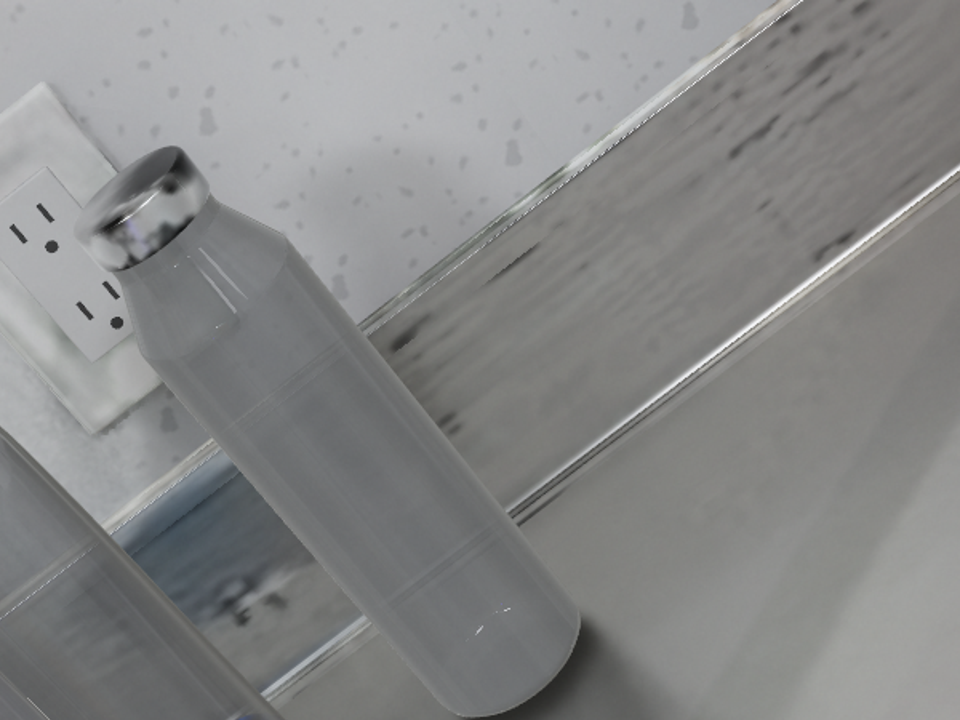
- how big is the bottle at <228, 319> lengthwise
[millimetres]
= 224
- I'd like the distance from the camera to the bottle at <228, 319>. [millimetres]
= 701
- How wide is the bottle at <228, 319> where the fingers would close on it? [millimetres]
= 59
